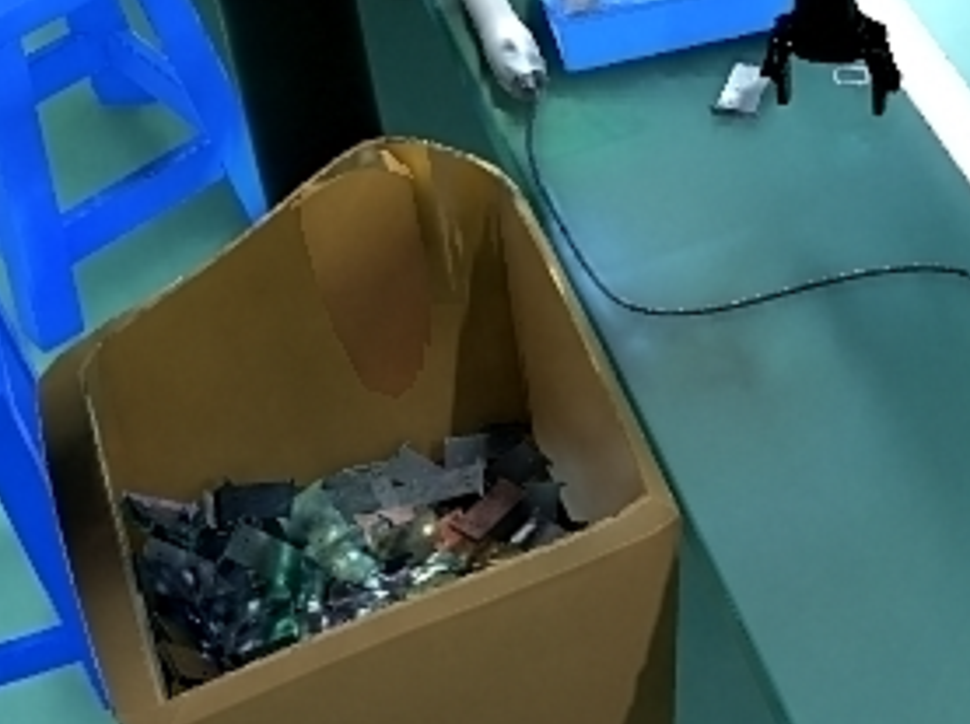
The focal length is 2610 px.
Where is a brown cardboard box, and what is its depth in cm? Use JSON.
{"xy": [330, 292], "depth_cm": 230.4}
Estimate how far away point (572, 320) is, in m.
2.072
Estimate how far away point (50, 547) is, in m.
2.667
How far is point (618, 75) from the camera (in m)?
2.334
